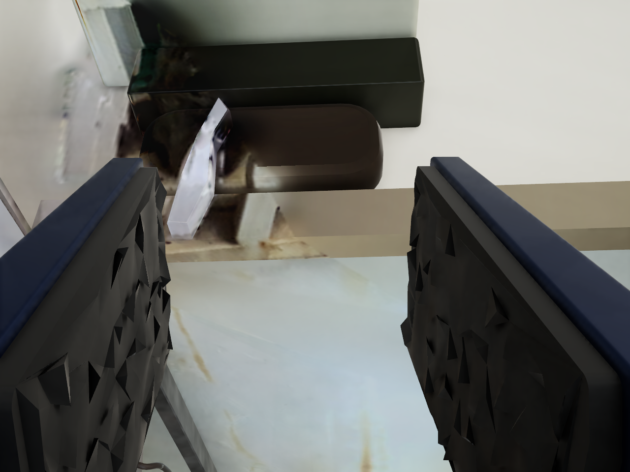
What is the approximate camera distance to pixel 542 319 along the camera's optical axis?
4.6 centimetres

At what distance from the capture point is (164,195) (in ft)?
0.274

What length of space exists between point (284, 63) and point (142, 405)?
1.924 feet

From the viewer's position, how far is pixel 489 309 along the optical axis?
5.4 centimetres

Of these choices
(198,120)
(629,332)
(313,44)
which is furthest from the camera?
(313,44)

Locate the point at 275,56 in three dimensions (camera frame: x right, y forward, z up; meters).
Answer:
(-0.036, 0.638, 0.166)

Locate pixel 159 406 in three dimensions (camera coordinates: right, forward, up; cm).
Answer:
(-16.9, 74.7, -18.6)

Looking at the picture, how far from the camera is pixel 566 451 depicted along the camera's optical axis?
0.137 feet

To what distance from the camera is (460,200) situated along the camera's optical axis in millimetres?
71

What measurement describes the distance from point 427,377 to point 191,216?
1.468ft

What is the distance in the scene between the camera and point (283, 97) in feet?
2.035

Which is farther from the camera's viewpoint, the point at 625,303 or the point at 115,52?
the point at 115,52

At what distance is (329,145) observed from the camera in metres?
0.579

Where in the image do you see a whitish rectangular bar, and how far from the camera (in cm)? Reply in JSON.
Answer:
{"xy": [193, 179], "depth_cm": 53.3}

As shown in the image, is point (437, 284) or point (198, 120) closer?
point (437, 284)

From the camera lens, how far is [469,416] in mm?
63

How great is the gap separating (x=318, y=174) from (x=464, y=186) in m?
0.492

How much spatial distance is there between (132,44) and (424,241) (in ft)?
2.110
